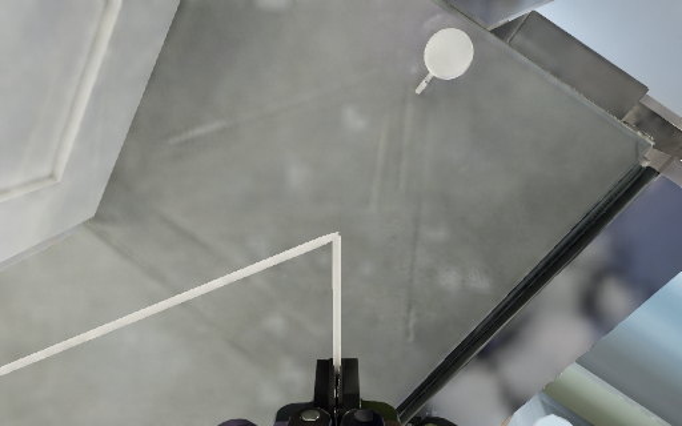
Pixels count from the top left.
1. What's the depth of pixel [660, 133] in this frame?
316 millimeters
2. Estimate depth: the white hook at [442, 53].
280 millimeters
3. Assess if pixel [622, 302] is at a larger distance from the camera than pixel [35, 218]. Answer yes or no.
yes
